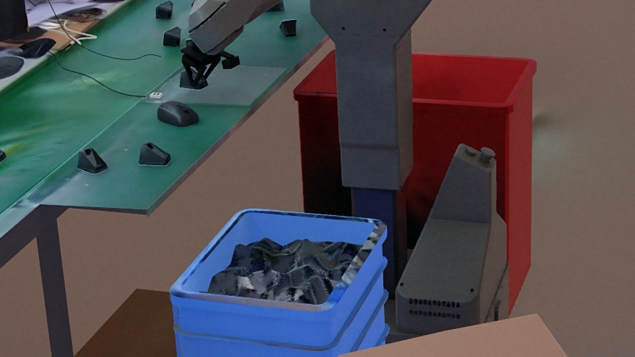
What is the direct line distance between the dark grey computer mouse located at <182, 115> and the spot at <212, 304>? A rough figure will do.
0.8 m
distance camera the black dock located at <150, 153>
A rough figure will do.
3.5 m
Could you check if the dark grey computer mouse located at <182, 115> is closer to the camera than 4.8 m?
Yep
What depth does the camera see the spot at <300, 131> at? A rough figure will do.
4.4 m
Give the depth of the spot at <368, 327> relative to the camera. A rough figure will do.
3.2 m
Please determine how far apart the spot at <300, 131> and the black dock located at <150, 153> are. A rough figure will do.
1.0 m
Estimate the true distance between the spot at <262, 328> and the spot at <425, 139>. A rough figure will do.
1.4 m
